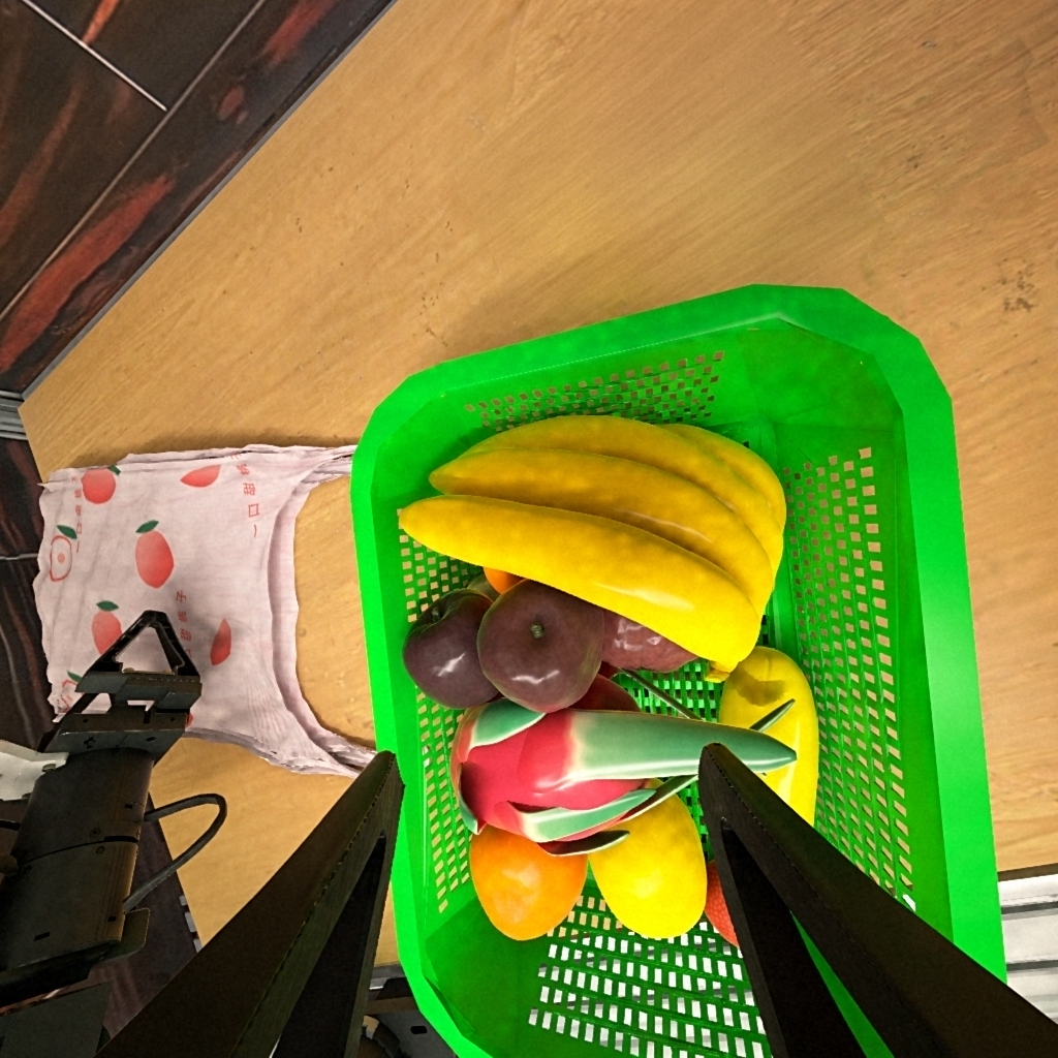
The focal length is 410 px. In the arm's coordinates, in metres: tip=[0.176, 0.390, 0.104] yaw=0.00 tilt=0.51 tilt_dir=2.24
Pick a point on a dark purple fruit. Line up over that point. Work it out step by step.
Dark purple fruit: pixel (551, 627)
Where the gripper would land: (610, 620)
Gap right in the image ≈ -0.021 m
Gap up in the image ≈ 0.006 m
Image right, in the arm's axes = (cos(yaw), sin(yaw)) = (cos(0.00), sin(0.00)) = (1.000, 0.000)
Image up, in the arm's axes = (-sin(yaw), cos(yaw)) = (0.000, 1.000)
Move = gap right · image right + gap up · image up = -0.021 · (1.000, 0.000) + 0.006 · (0.000, 1.000) = (-0.021, 0.006) m
Goal = tip + move = (0.176, 0.390) + (-0.021, 0.006) = (0.155, 0.396) m
Length of the move = √((-0.021)² + 0.006²) = 0.022 m
Lined up to begin with (within 0.02 m)? 0.022 ≥ 0.02, so no
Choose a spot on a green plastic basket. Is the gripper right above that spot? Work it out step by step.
Green plastic basket: pixel (808, 359)
Where the gripper would land: (610, 620)
Gap right in the image ≈ 0.085 m
Gap up in the image ≈ 0.119 m
Image right, in the arm's axes = (cos(yaw), sin(yaw)) = (cos(0.00), sin(0.00)) = (1.000, 0.000)
Image up, in the arm's axes = (-sin(yaw), cos(yaw)) = (0.000, 1.000)
Move = gap right · image right + gap up · image up = 0.085 · (1.000, 0.000) + 0.119 · (0.000, 1.000) = (0.085, 0.119) m
Goal = tip + move = (0.176, 0.390) + (0.085, 0.119) = (0.261, 0.509) m
Length of the move = √(0.085² + 0.119²) = 0.146 m
Lined up (within 0.02 m)? 0.146 ≥ 0.02, so no
